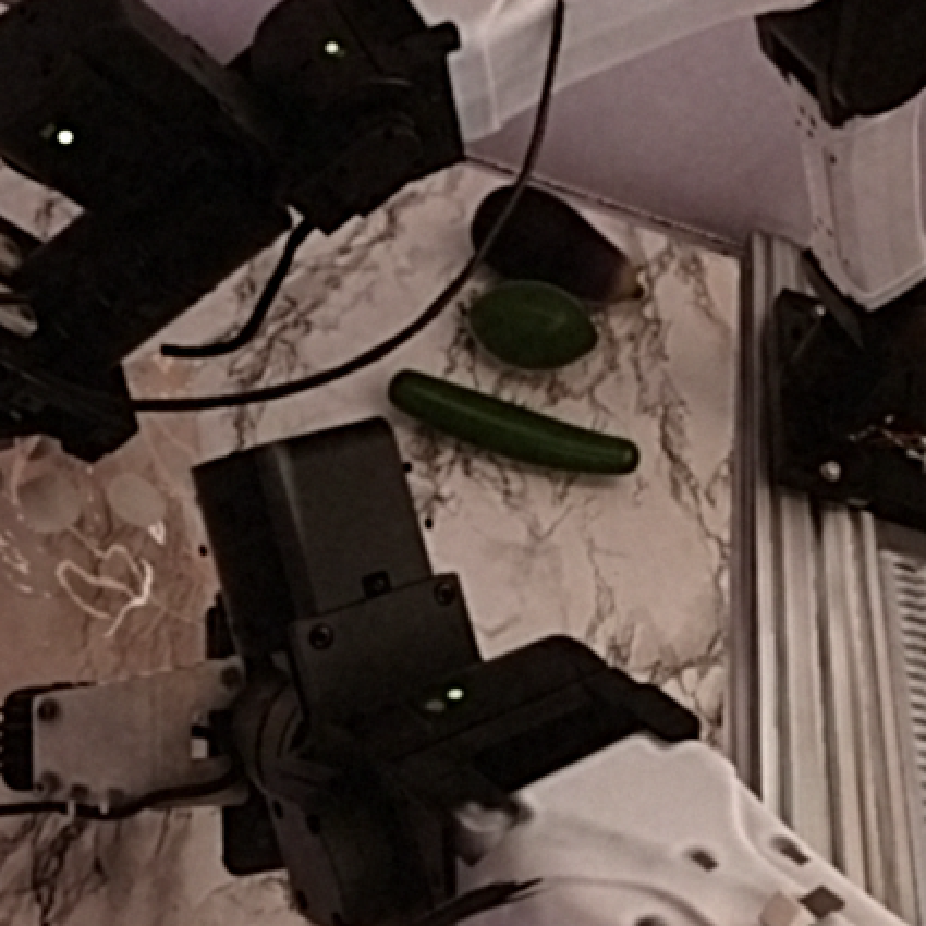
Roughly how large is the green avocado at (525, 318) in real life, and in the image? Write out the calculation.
Real size ≈ 7.1 cm
Edges: (502, 283), (559, 369)
Size in pixels = √((559 - 502)² + (369 - 283)²) = 103 px
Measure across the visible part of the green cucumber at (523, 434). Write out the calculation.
Real size ≈ 16.8 cm
Edges: (385, 390), (634, 470)
Size in pixels = √((634 - 385)² + (470 - 390)²) = 262 px
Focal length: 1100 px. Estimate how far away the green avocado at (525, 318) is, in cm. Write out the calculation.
Distance from the camera = focal length · real size / size in pixels = 1100 · 7.1 / 103 = 75.8 cm
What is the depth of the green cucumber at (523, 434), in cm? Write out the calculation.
Distance from the camera = focal length · real size / size in pixels = 1100 · 16.8 / 262 = 70.5 cm
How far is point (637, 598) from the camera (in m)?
0.67
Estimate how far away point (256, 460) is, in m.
0.31
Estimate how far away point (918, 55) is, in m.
0.50
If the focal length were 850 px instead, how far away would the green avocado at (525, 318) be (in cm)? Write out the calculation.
Distance from the camera = focal length · real size / size in pixels = 850 · 7.1 / 103 = 58.6 cm
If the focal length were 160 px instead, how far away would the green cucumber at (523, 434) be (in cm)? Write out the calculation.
Distance from the camera = focal length · real size / size in pixels = 160 · 16.8 / 262 = 10.3 cm
